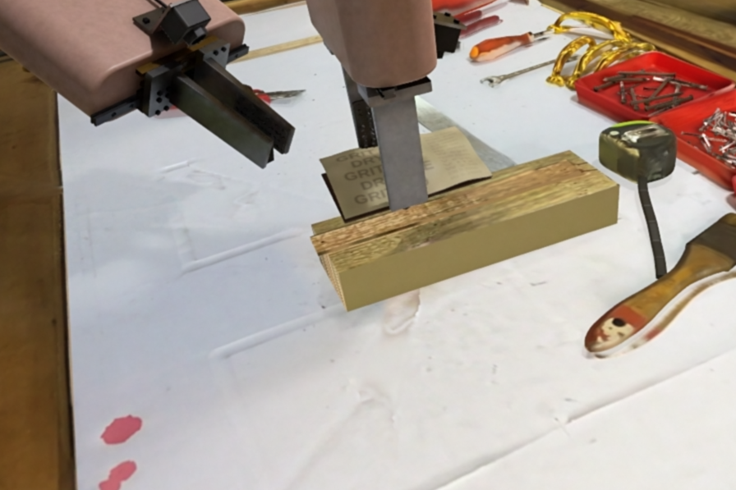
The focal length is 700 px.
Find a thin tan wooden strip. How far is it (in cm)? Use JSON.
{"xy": [473, 195], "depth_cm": 52.4}
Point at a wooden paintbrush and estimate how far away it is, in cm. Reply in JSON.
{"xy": [729, 242], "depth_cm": 49.2}
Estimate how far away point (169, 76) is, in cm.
49.2
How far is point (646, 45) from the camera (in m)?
0.76
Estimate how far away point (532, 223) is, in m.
0.51
